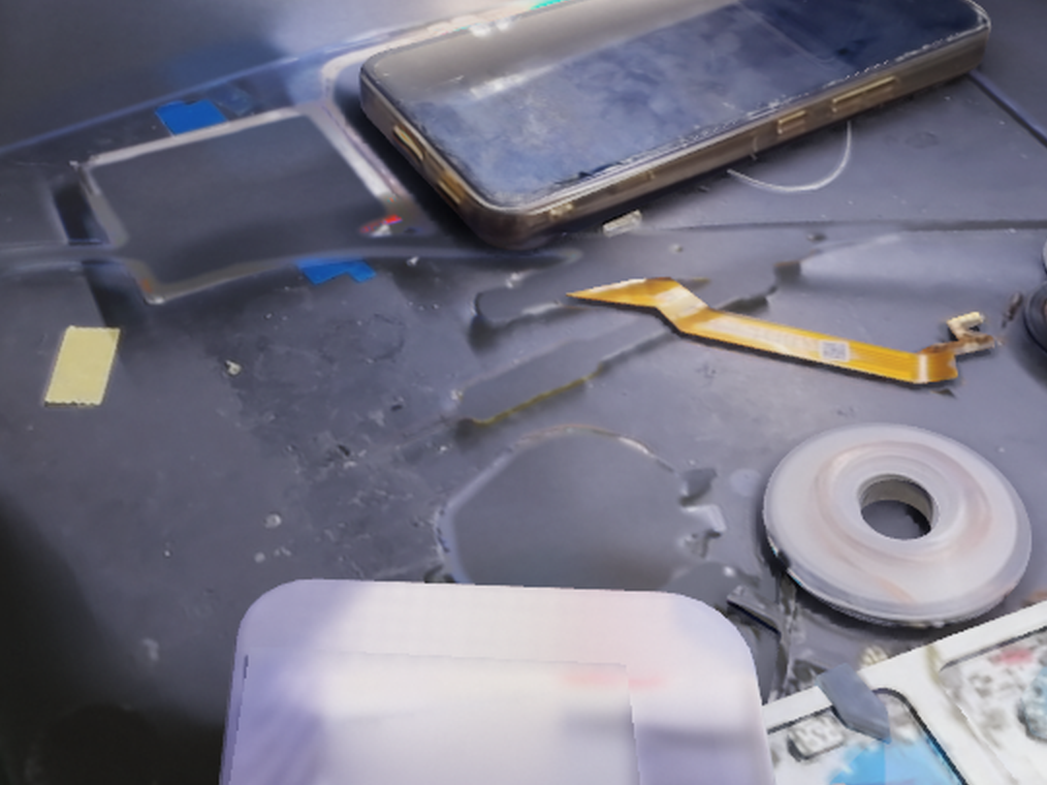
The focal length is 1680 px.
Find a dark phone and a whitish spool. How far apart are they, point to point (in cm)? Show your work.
Dark phone: pixel (664, 97), depth ≈ 43.1 cm
Whitish spool: pixel (966, 539), depth ≈ 33.4 cm
Difference across the image ≈ 11.4 cm
Depth difference = 43.1 - 33.4 = 9.7 cm
Total distance = √(difference across the image² + depth difference²) = √(11.4² + 9.7²) = 15.0 cm
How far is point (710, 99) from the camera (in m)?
0.43
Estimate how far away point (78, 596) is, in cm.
33.5
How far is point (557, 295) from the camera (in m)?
0.40
